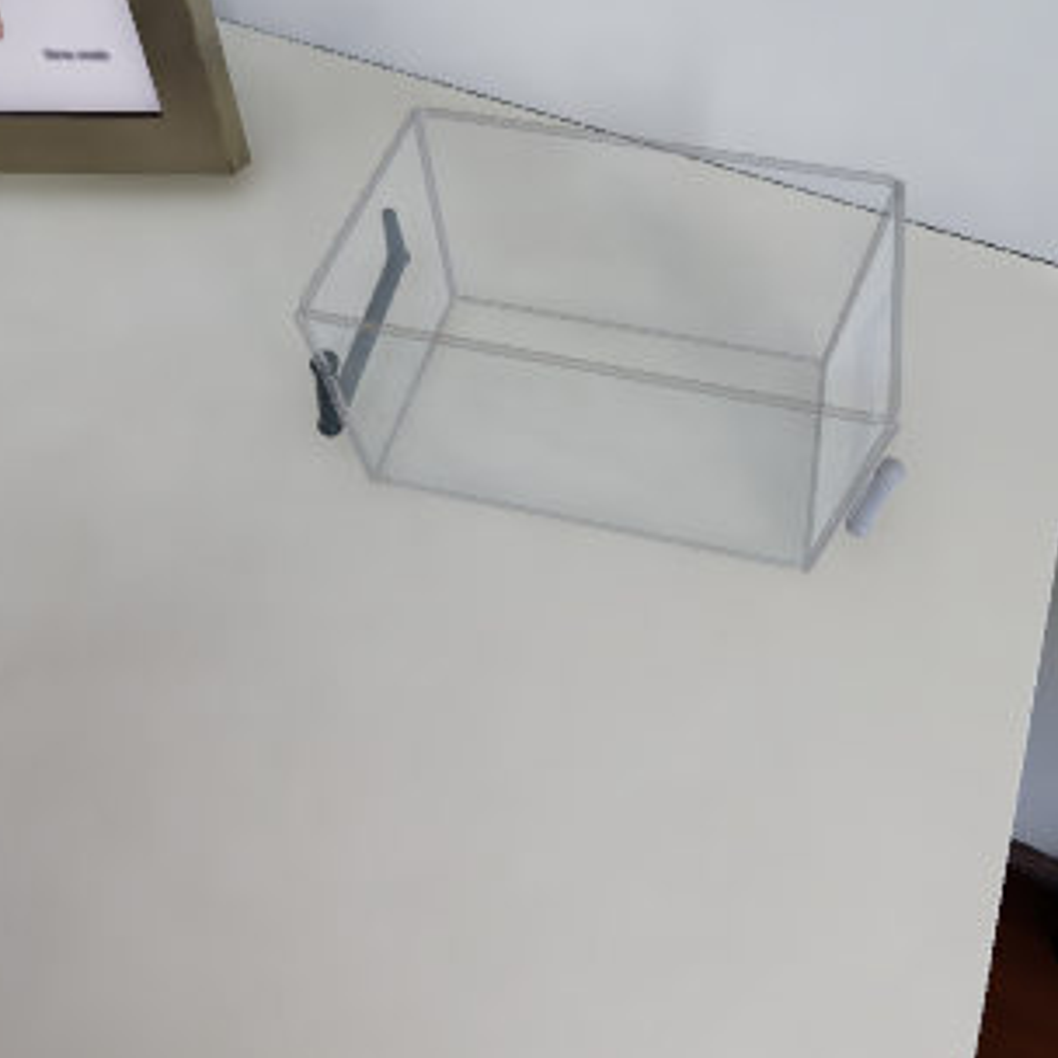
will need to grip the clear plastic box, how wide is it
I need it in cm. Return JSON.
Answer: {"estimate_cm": 14}
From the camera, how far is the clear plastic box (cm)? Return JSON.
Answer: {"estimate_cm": 16}
